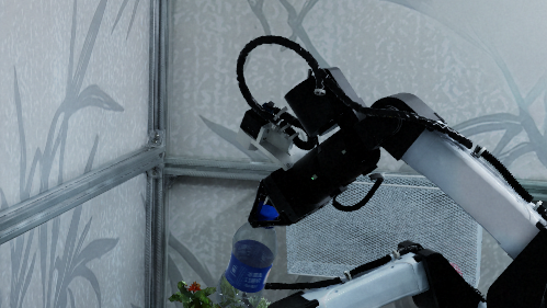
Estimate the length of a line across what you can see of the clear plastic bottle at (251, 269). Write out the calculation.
Real size ≈ 5.3 cm
Endpoints: (229, 262), (268, 275)
Size in pixels = √((268 − 229)² + (275 − 262)²) = 41 px
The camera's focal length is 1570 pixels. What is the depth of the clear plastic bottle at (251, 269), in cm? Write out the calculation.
Distance from the camera = focal length × real size / size in pixels = 1570 × 5.3 / 41 = 203.0 cm
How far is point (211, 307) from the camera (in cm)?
258.2
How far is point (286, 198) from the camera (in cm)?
190.6
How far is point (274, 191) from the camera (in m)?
1.911
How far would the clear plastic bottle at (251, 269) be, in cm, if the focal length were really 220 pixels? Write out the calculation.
Distance from the camera = focal length × real size / size in pixels = 220 × 5.3 / 41 = 28.4 cm
